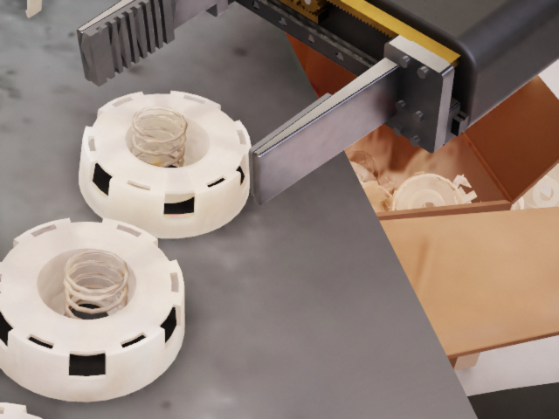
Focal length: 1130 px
Straight-line distance, the white plastic ring @ 39,273 to the surface at 249,12: 213mm.
The camera sees the surface at 209,189 at a depth of 410mm.
The white plastic ring @ 39,273 is at a depth of 370mm.
The surface at 482,221 appears at a camera distance of 1009mm.
Between the surface at 482,221 and the surface at 439,289, the distance is 100mm.
The camera sees the surface at 15,337 at a depth of 349mm.
